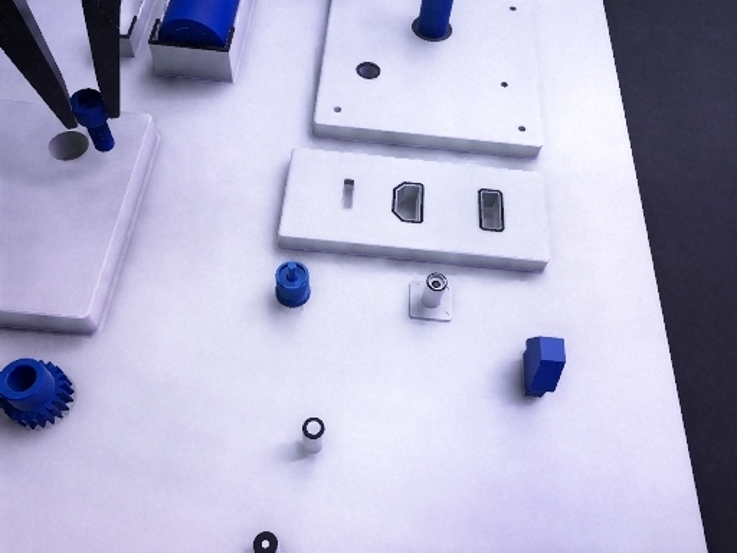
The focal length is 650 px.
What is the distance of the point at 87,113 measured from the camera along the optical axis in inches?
9.46

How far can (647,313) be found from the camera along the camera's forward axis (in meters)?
0.277

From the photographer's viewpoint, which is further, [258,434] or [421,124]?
[421,124]

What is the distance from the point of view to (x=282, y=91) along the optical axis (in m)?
0.327

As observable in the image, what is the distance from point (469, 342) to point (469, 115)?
0.118 meters

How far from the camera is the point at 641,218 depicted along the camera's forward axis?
30.4cm

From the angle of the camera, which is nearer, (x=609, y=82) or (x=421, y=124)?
(x=421, y=124)

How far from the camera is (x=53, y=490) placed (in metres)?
0.223

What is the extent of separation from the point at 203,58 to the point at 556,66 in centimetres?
18.6

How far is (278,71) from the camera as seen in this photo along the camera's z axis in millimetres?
334

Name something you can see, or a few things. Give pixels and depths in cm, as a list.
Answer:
- blue cylinder (428,22): 33.6 cm
- small blue block (547,353): 23.5 cm
- small blue fastener (89,114): 24.0 cm

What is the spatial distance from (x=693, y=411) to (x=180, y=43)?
0.281m

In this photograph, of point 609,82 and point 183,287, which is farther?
point 609,82

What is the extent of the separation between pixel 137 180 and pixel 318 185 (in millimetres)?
79

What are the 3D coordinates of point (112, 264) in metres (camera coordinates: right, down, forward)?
(-0.104, -0.005, 0.262)

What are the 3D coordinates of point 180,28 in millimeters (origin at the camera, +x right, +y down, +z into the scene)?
(-88, -117, 305)

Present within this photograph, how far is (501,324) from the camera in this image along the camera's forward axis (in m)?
0.269

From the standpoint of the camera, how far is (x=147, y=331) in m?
0.255
